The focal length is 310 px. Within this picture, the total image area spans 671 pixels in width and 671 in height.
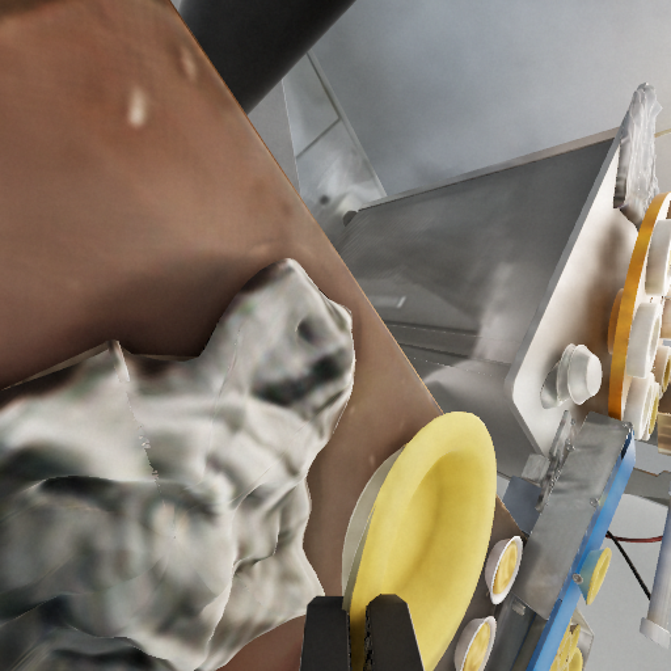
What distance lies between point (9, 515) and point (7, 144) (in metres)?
0.10

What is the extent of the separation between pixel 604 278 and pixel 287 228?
1.914 feet

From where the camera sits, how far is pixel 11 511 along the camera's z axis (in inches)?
3.26

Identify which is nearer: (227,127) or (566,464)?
(227,127)

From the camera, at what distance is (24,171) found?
0.300 feet

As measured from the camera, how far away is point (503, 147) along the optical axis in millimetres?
912

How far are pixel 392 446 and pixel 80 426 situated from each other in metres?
0.18

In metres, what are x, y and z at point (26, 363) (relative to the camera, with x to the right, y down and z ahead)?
(-0.097, 0.009, 0.097)

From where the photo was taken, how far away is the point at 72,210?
0.10m

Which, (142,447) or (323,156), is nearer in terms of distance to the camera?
(142,447)

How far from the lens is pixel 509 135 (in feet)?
2.89

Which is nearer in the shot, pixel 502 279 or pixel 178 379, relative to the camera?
pixel 178 379

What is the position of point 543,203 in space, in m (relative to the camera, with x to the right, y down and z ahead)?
(0.370, -0.234, 0.554)

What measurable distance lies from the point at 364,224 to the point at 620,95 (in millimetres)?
643

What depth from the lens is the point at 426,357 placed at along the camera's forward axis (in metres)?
0.52

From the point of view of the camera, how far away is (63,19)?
0.303 feet

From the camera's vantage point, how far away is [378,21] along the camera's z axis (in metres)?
0.85
